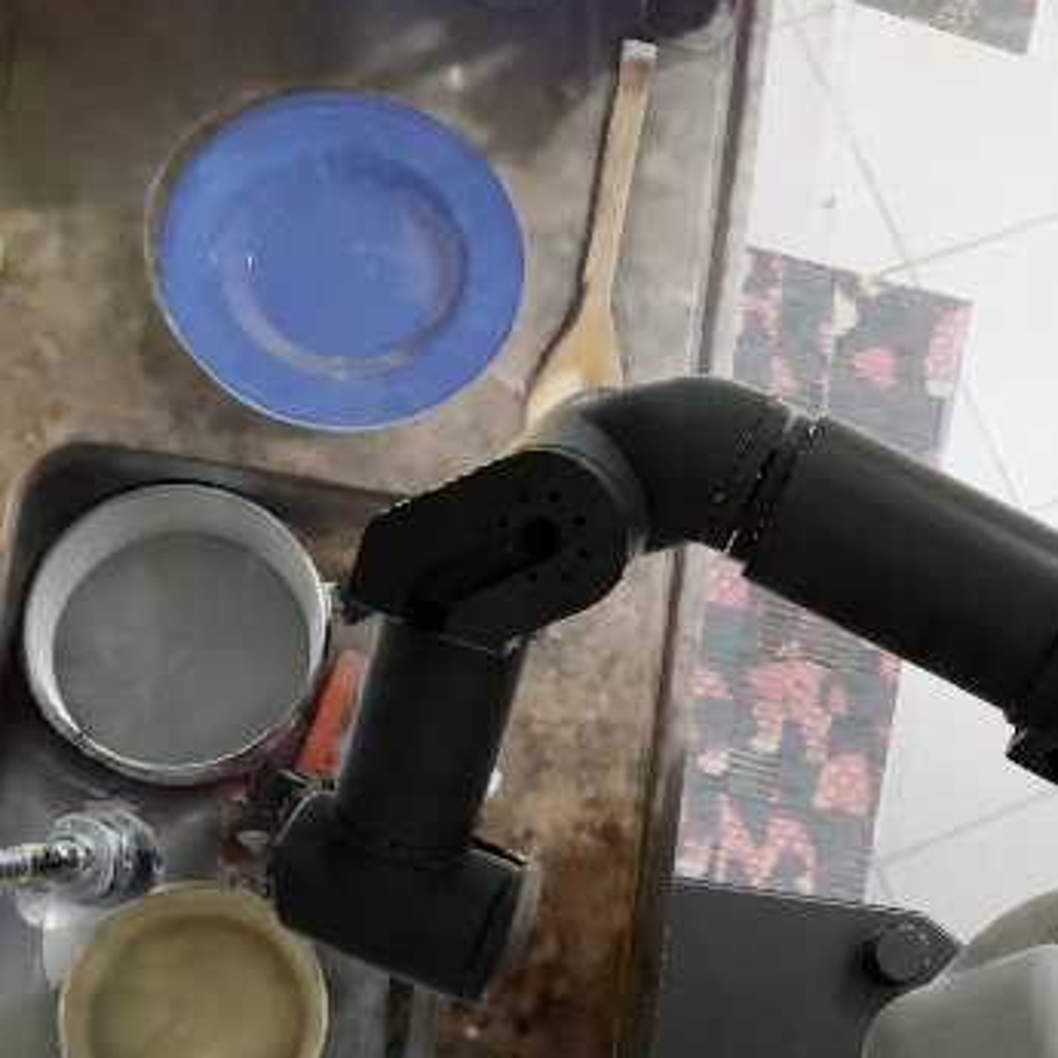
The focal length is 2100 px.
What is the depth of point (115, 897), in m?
1.048
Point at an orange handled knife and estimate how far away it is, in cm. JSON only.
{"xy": [317, 749], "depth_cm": 143.3}
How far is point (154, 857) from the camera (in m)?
1.067
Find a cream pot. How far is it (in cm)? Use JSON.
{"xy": [148, 1010], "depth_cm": 138.4}
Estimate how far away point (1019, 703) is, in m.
0.934
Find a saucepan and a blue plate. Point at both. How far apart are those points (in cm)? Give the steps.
Saucepan: at (225, 663), depth ≈ 142.6 cm
Blue plate: at (289, 253), depth ≈ 137.0 cm
Gap in the image plane ≈ 27.3 cm
Depth gap = 142.6 - 137.0 = 5.6 cm
Straight-line distance = √(gap in the image plane² + depth gap²) = √(27.3² + 5.6²) = 27.9 cm
